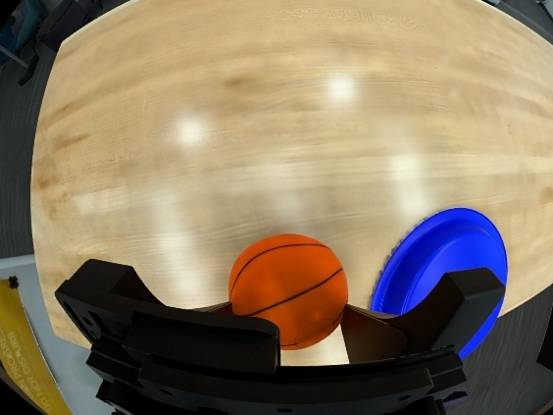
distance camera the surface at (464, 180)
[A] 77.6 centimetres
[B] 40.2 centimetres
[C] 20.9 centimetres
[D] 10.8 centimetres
C
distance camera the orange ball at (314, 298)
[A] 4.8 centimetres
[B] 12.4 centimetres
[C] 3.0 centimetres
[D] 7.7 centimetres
B
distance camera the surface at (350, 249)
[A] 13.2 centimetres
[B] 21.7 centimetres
B
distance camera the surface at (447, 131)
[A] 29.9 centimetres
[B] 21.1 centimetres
B
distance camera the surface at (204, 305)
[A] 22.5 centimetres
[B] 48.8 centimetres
A
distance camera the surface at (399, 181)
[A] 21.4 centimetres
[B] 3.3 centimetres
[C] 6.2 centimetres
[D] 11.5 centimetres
A
